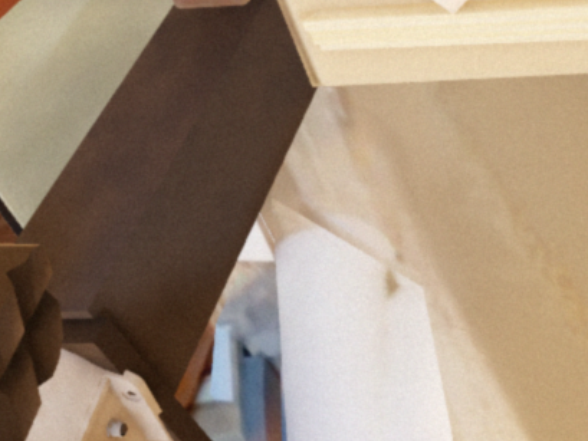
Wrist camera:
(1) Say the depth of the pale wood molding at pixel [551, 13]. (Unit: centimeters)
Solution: Roughly 48.2 cm
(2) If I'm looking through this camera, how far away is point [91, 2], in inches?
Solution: Roughly 55.7 in
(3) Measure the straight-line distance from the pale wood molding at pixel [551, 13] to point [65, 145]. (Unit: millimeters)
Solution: Roughly 984 mm
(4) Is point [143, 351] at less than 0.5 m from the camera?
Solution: No
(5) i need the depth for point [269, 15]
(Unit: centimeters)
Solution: Roughly 114.2 cm
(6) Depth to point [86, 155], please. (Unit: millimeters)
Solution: Roughly 1053 mm
